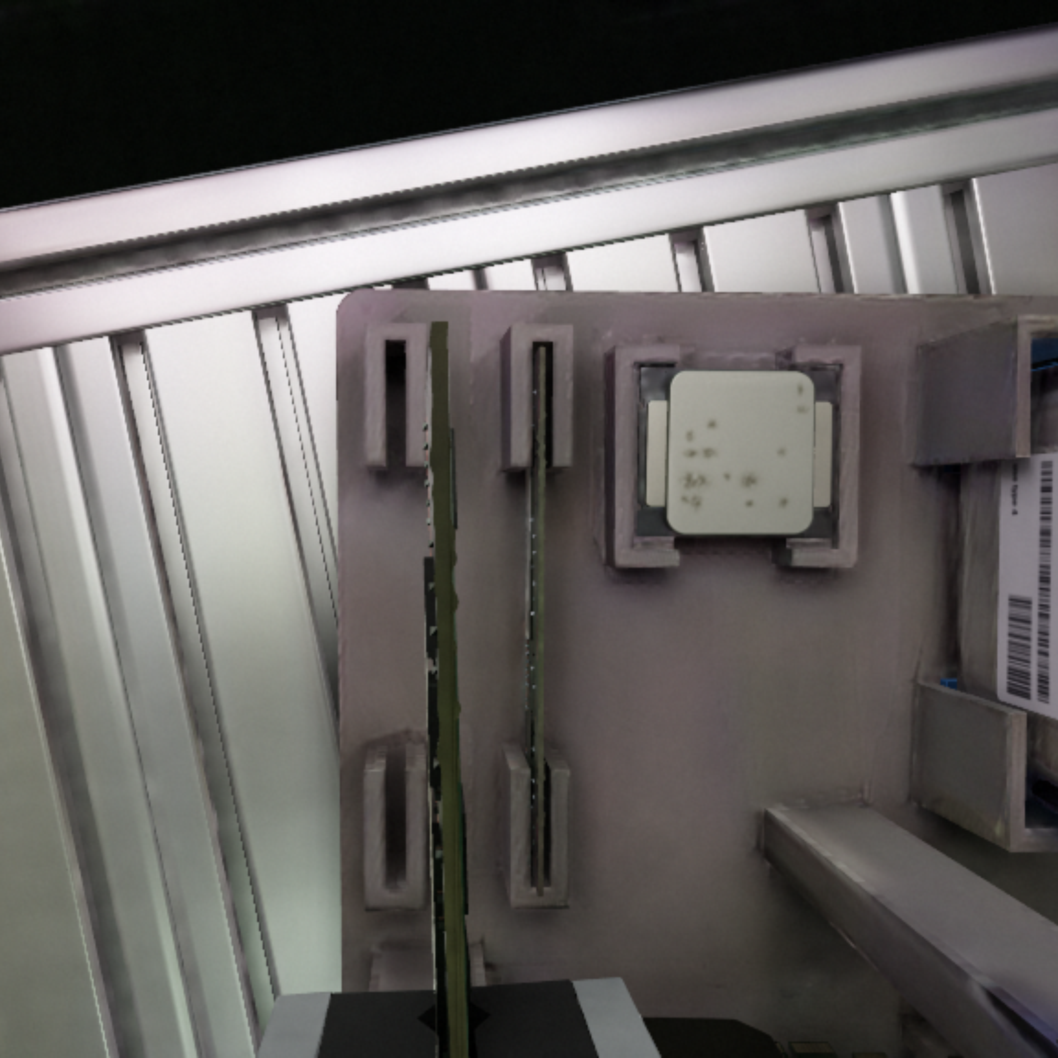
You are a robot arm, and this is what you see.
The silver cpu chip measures 53 millimetres across.
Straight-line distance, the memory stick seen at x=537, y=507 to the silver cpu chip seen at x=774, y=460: 66 millimetres.
